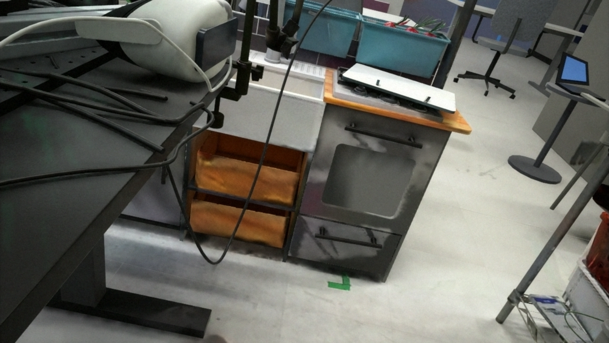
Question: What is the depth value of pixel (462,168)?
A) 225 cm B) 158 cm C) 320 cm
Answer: A) 225 cm

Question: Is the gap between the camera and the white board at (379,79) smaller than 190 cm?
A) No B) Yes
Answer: B) Yes

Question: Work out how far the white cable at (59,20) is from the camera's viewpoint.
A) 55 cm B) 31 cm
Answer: B) 31 cm

